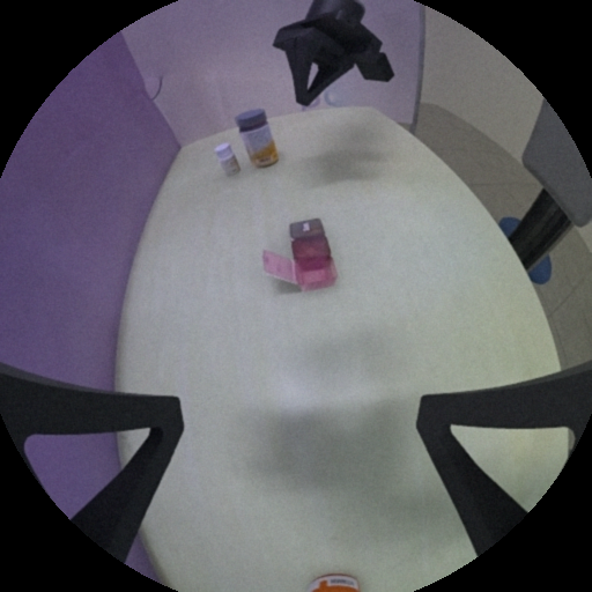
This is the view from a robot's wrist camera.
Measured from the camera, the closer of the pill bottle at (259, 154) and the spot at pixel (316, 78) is the spot at pixel (316, 78).
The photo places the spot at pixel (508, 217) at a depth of 0.553 m.
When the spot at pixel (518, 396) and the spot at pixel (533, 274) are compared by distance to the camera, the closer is the spot at pixel (518, 396).
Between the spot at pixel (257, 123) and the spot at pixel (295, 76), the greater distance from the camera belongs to the spot at pixel (257, 123).
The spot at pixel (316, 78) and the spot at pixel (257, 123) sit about 0.148 m from each other.
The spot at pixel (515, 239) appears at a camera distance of 0.340 m.
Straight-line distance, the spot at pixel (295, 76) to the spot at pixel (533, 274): 0.902 m.
